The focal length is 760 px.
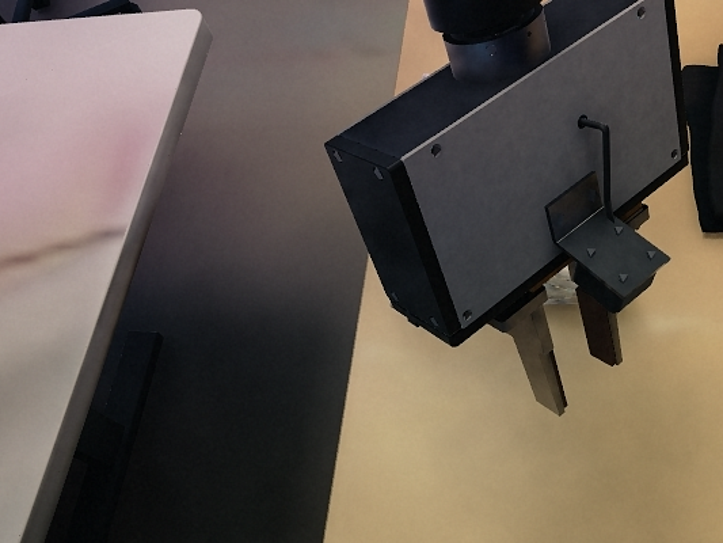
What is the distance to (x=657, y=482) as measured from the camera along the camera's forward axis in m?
0.537

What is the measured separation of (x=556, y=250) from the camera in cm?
30.4

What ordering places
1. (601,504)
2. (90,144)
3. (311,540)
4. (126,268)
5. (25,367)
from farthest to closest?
(311,540)
(90,144)
(126,268)
(25,367)
(601,504)

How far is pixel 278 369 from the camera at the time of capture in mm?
1486

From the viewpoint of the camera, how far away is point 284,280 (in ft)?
5.184

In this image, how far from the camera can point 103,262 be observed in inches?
27.08

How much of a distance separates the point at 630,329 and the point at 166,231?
1.305 metres

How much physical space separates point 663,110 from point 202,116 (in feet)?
5.445

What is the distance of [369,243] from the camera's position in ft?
0.988

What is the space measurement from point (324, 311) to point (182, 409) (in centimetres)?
33.8

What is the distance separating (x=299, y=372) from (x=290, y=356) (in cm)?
4.0

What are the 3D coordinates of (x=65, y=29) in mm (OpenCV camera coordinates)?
(-332, -272, 859)

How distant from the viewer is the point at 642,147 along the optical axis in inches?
12.27

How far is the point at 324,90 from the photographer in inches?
70.95

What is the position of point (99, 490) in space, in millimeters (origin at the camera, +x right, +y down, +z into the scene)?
(-488, 409, 1425)

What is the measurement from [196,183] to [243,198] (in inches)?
5.34

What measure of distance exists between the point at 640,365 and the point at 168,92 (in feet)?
1.699

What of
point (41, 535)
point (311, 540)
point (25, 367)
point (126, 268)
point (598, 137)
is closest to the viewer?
point (598, 137)

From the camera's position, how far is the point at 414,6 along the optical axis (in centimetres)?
81.7

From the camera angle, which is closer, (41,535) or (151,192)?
(41,535)

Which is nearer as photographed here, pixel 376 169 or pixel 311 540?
pixel 376 169

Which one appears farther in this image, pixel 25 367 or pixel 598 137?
pixel 25 367

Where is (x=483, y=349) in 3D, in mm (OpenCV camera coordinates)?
(99, 63, 616)
